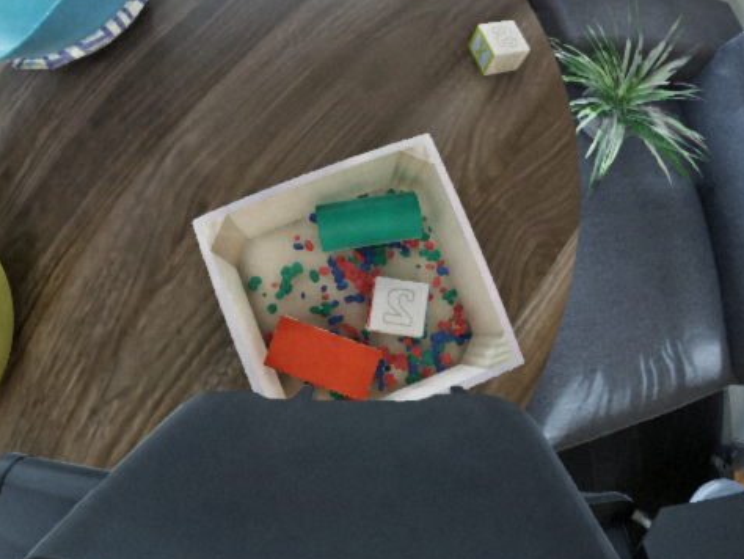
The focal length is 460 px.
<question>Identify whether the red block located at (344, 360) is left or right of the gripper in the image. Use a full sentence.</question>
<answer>Relative to the end effector, the red block located at (344, 360) falls on the left.</answer>
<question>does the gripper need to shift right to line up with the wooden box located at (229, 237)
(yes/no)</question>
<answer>No</answer>
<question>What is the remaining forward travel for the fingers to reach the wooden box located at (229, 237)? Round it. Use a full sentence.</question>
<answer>Along where the gripper points, the separation between its tips and the wooden box located at (229, 237) is 0.10 metres.</answer>
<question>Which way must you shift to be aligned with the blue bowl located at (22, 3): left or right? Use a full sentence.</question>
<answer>In the photo, the blue bowl located at (22, 3) is found to the left of the gripper.</answer>
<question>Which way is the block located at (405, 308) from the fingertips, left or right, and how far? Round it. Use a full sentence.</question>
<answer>In the left-right direction, the block located at (405, 308) is displaced from the claw by 0.01 metres to the right.</answer>
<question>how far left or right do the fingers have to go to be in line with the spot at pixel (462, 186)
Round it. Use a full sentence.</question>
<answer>Measured left/right from the fingertips, the spot at pixel (462, 186) sits 0.05 metres to the right.</answer>
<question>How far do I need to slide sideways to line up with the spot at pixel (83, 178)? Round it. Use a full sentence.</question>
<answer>To line the gripper up with the spot at pixel (83, 178), it needs to move 0.22 metres to the left.</answer>
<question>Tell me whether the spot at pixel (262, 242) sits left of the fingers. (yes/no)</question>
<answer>Yes</answer>
